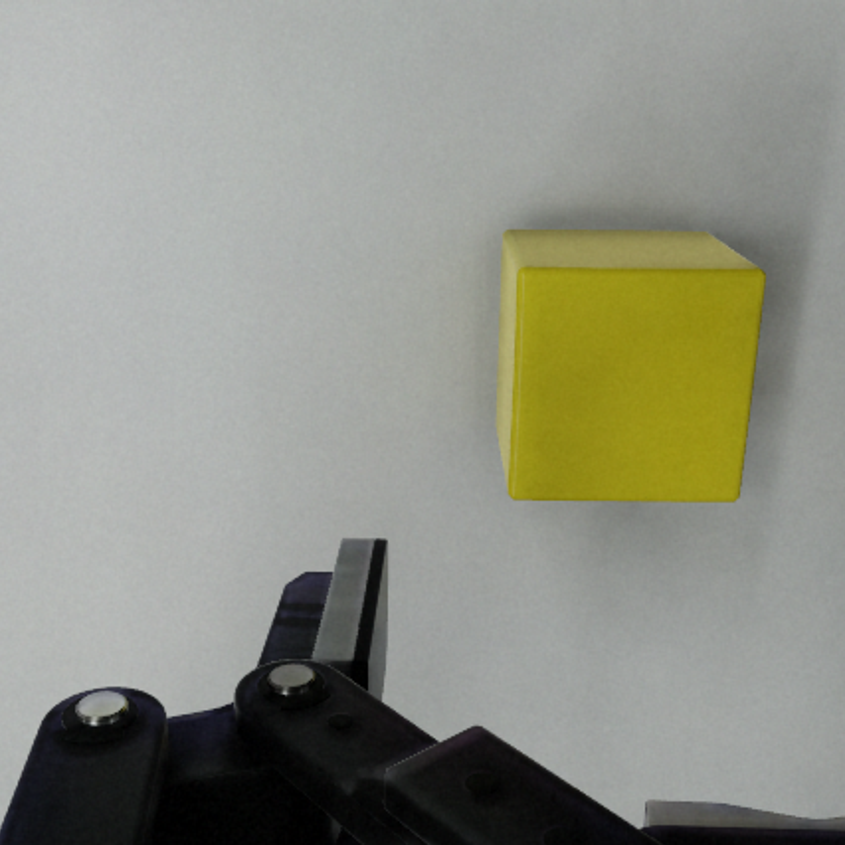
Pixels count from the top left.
side offset from the jaws to the yellow block at column 592, row 394: Left: 5 millimetres.
axial distance tip to the yellow block at column 592, row 394: 54 millimetres.
axial distance tip to the point at column 4, row 790: 103 millimetres.
TCP approach distance the point at column 640, row 525: 103 millimetres.
pre-approach end effector alignment for the point at column 4, row 790: Left: 163 millimetres, down: 124 millimetres.
